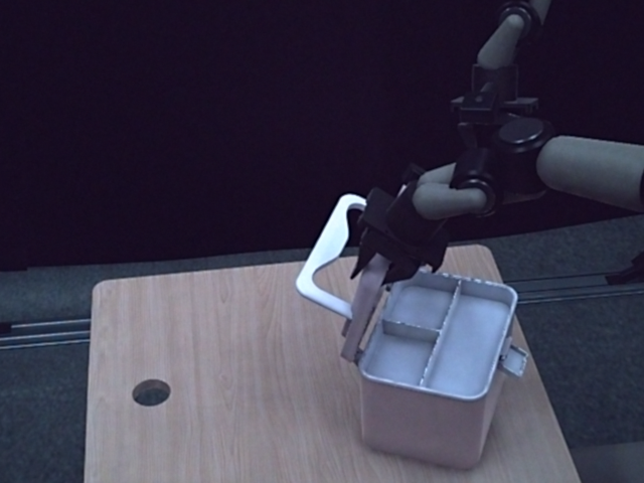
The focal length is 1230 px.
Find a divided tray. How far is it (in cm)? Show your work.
Location: (471, 317)
Endpoints: (377, 319), (502, 347)
Span in the image = √((502 - 377)² + (347 - 319)²) = 128 px
Physical span ≈ 15.9 cm
Distance from the camera = focal length × physical span / span in the image = 1230 × 15.9 / 128 = 152.8 cm
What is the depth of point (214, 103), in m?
2.70
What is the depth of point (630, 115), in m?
2.79
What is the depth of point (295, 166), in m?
2.80
